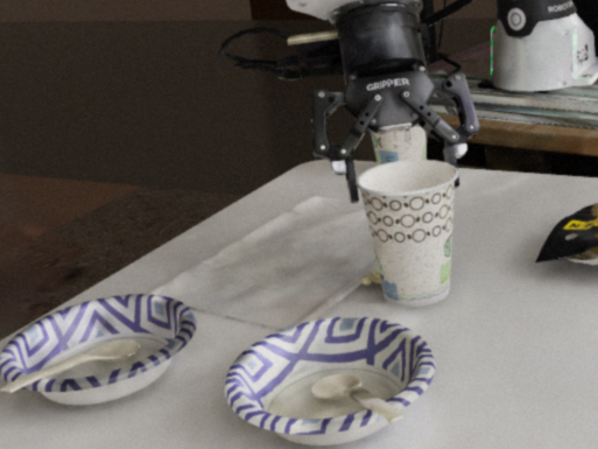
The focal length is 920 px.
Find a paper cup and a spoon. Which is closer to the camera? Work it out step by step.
Paper cup: pixel (401, 239), depth ~ 77.9 cm
Spoon: pixel (346, 384), depth ~ 68.8 cm
Compare the depths: 68.8 < 77.9
Closer to the camera: spoon
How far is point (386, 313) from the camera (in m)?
0.804
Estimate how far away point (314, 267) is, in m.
0.903
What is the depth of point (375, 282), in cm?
86.4
